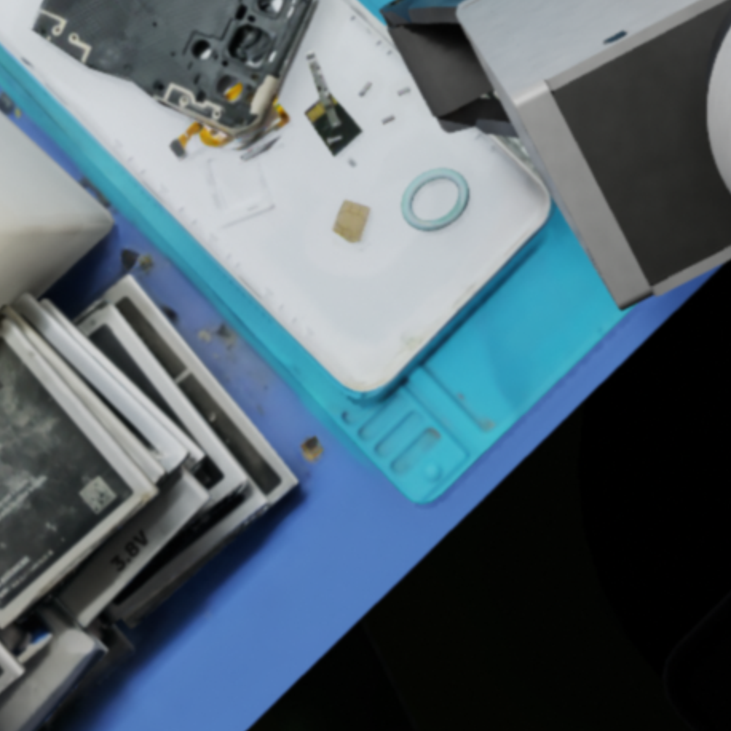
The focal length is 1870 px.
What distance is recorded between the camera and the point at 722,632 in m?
0.810

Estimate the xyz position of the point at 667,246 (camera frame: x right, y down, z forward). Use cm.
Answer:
(4.8, -1.9, 29.6)

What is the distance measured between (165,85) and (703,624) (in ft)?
1.364

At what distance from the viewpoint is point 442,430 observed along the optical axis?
52.1cm

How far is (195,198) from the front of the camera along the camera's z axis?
0.524 metres

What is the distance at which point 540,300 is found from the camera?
518 mm

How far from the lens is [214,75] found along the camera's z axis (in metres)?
0.512

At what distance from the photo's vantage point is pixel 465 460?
20.51 inches

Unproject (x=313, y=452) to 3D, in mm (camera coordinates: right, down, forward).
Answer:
(-14, 24, 526)

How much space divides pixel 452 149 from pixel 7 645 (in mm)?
178

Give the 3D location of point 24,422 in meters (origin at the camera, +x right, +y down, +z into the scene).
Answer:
(-0.087, 0.014, 0.480)

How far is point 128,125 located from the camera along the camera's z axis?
525 millimetres

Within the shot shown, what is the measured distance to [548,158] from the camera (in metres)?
0.290

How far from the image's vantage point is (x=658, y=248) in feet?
0.972
